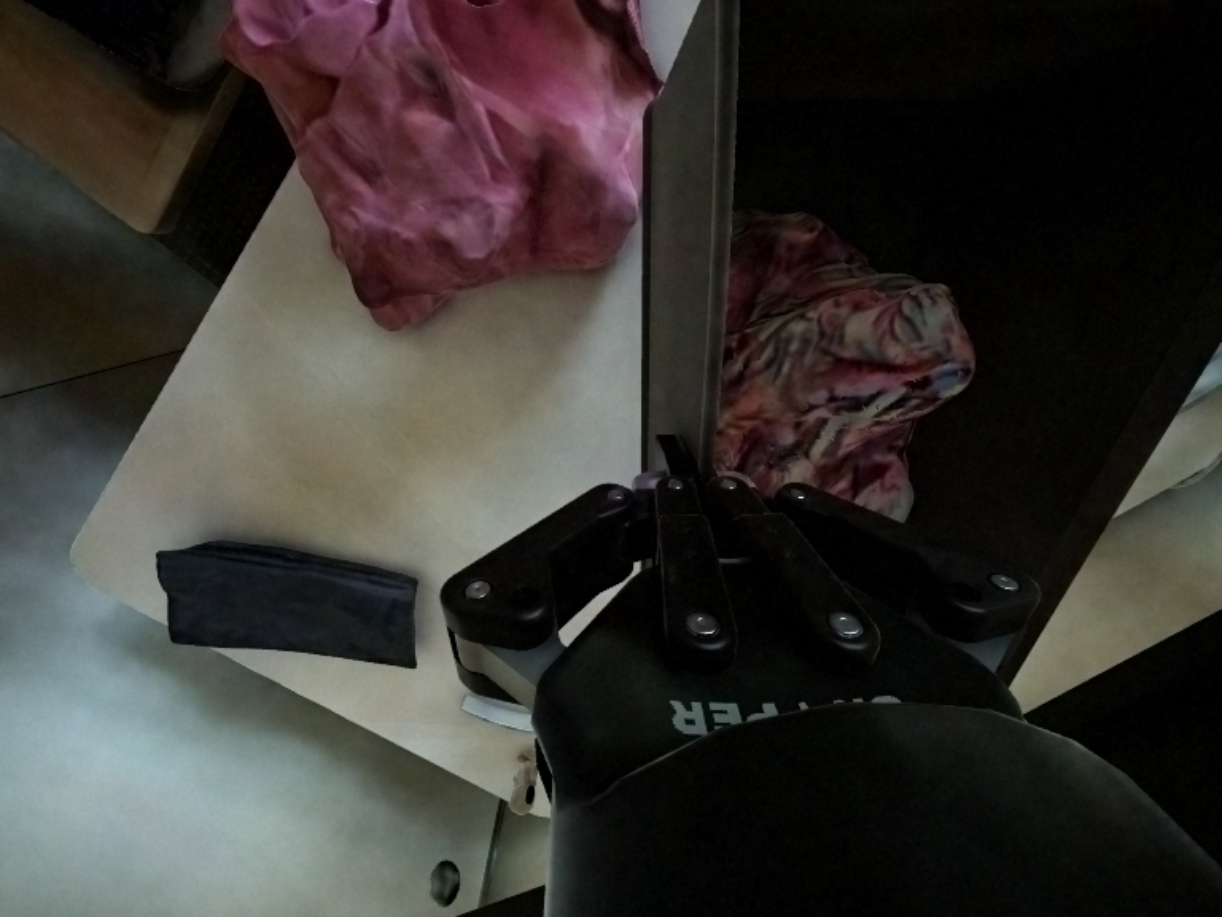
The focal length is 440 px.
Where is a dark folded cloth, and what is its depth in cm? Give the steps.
Location: (341, 621)
Edges: (162, 588), (413, 614)
Size in pixels = √((413 - 162)² + (614 - 588)²) = 252 px
Real size ≈ 25.5 cm
Distance = focal length · real size / size in pixels = 440 · 25.5 / 252 = 44.5 cm
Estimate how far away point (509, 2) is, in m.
0.23
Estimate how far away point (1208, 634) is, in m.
0.24
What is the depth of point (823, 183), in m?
0.21
